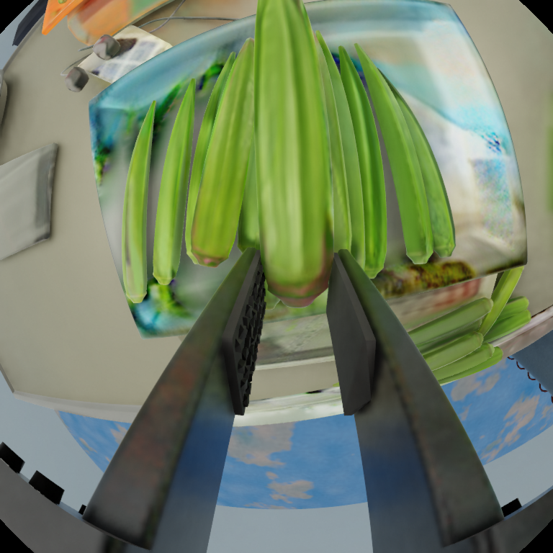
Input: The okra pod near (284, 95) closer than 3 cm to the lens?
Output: Nope.
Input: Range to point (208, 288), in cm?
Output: 19.1 cm.
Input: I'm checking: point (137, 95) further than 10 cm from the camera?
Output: Yep.
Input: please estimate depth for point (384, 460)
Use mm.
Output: 31 mm.
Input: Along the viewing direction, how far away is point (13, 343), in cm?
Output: 48.1 cm.
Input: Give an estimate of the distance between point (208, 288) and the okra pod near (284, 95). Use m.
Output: 0.154 m.
